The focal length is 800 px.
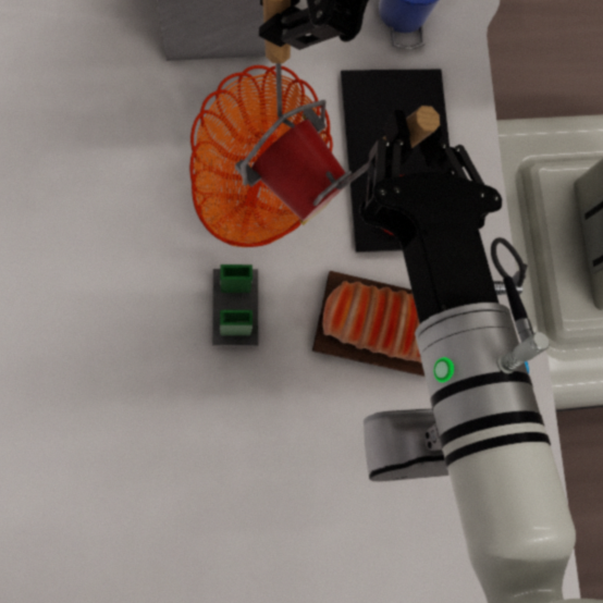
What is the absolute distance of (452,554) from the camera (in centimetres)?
75.3

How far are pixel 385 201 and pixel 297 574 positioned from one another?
41.1 cm

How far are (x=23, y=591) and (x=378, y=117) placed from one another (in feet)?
1.867

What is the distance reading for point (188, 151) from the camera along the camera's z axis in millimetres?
810

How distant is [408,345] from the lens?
0.751 metres

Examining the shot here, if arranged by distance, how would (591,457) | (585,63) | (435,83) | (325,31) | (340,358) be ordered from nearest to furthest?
(325,31), (340,358), (435,83), (591,457), (585,63)

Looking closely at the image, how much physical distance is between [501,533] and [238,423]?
39.8 cm

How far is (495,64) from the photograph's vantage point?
1692mm

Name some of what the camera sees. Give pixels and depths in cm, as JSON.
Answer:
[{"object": "rack", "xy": [231, 304], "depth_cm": 77.7}, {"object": "blue container", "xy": [407, 15], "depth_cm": 82.0}, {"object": "orange basket", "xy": [242, 237], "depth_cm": 77.3}, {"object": "red pail", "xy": [296, 163], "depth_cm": 65.4}]

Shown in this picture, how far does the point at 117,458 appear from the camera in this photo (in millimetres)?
743

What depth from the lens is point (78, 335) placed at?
30.03 inches

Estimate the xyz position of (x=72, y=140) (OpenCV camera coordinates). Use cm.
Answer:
(-22.8, -16.0, 80.1)

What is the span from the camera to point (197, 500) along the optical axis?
742 mm

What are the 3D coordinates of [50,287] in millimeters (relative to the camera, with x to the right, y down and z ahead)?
(-240, -13, 770)

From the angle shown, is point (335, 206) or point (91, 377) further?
point (335, 206)

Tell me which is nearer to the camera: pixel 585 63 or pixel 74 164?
pixel 74 164

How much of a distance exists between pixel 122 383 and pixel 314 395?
18.3 cm

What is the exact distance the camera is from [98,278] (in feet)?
2.545
